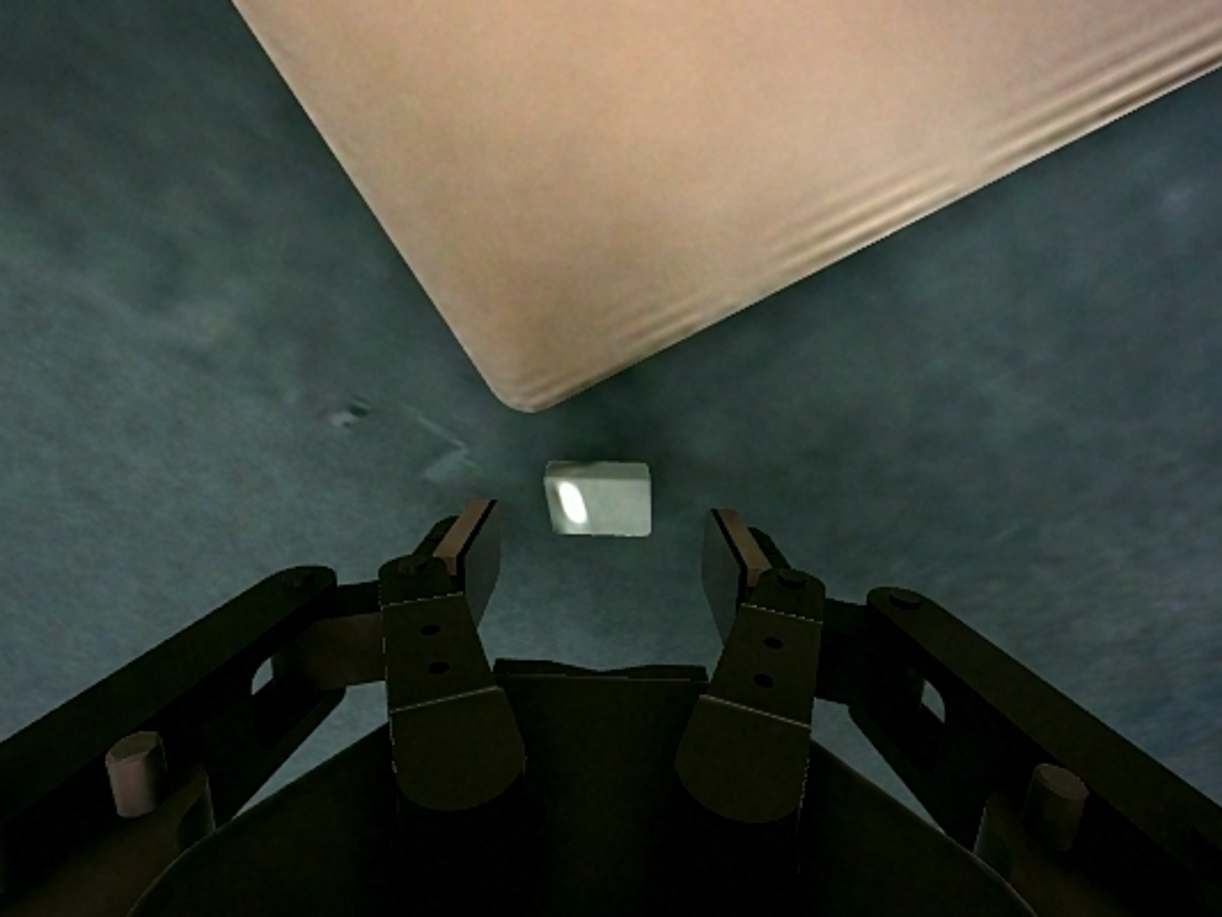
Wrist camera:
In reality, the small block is 0.028 m wide.
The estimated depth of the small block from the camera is 0.163 m.
